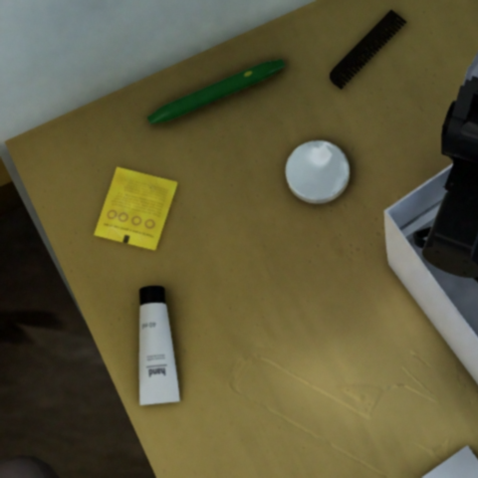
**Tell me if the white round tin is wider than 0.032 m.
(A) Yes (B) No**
A

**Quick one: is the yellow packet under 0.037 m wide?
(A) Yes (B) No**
B

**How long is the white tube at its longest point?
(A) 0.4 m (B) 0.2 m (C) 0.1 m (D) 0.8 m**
C

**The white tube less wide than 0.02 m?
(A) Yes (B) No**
B

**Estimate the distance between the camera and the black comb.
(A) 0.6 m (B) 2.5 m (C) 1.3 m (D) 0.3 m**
B

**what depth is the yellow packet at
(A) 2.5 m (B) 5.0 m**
A

